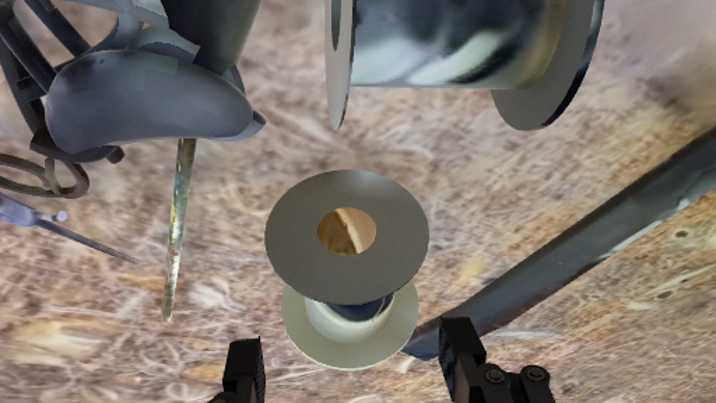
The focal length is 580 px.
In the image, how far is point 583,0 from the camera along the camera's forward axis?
10.6cm

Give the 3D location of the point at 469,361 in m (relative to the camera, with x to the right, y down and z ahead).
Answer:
(0.029, 0.042, 0.152)

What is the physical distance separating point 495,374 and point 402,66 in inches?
3.21

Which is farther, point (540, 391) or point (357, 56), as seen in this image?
point (540, 391)

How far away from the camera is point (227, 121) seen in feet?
0.451

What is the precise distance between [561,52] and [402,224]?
84 mm

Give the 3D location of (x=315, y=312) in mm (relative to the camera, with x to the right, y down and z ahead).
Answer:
(-15, 39, 200)

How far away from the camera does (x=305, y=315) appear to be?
215 millimetres

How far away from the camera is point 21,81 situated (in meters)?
0.148

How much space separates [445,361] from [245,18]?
108mm

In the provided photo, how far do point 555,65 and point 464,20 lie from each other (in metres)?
0.021

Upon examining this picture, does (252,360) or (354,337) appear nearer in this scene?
(252,360)

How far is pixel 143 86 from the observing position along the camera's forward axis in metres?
0.127

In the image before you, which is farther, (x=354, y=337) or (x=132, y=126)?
(x=354, y=337)

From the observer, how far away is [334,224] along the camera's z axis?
0.639 ft

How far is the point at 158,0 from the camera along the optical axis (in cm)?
12.6

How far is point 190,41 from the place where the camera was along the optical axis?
12.8 cm
